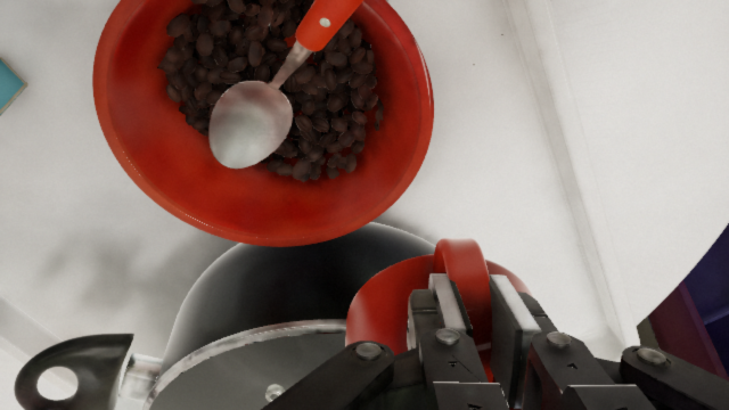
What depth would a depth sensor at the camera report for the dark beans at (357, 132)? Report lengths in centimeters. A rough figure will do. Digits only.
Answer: 31
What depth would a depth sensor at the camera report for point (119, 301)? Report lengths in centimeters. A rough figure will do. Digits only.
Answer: 43
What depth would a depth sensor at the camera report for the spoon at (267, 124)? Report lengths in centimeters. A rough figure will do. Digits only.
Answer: 31
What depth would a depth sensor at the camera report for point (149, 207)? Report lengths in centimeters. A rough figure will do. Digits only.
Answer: 37
